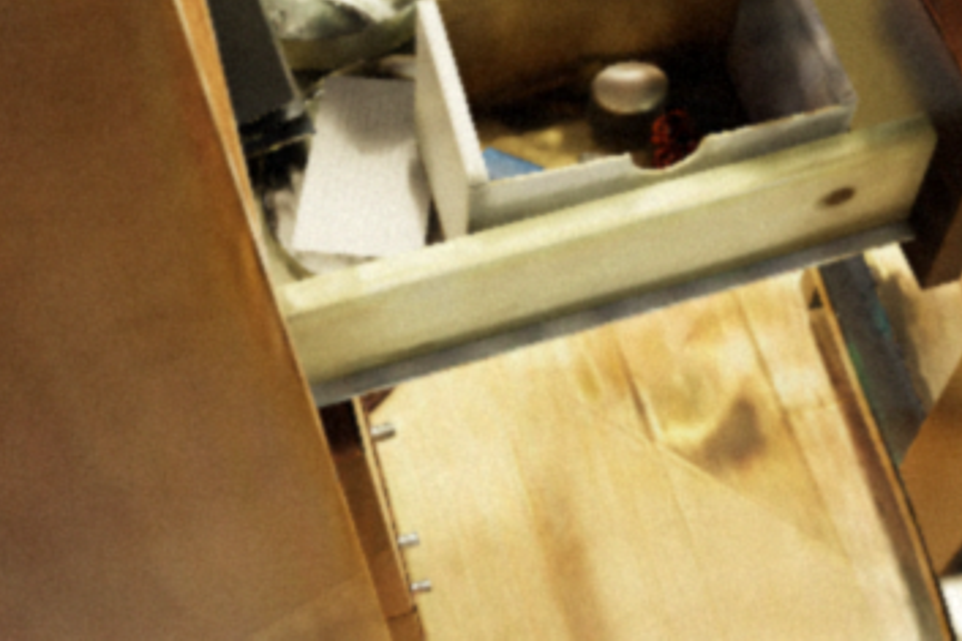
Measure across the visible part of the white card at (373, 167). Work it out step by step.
True size ~ 4.9 cm
Edges: (308, 159), (424, 174)
Size in the image = sqrt((424 - 308)**2 + (174 - 159)**2) = 117 px
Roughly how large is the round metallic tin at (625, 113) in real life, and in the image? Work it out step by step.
True size ~ 3.3 cm
Edges: (621, 141), (634, 62)
Size in the image = sqrt((634 - 621)**2 + (141 - 62)**2) = 80 px
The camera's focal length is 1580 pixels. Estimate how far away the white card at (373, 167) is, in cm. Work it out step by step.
Distance from the camera = focal length * true size / size in the image = 1580 * 4.9 / 117 = 66.2 cm
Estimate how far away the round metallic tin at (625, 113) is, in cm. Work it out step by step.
Distance from the camera = focal length * true size / size in the image = 1580 * 3.3 / 80 = 65.2 cm
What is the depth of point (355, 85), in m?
0.68
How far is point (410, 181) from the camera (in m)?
0.65
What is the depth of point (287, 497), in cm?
61.5
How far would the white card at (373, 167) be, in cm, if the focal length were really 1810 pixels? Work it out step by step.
Distance from the camera = focal length * true size / size in the image = 1810 * 4.9 / 117 = 75.8 cm
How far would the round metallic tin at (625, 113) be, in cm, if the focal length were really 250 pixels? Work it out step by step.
Distance from the camera = focal length * true size / size in the image = 250 * 3.3 / 80 = 10.3 cm
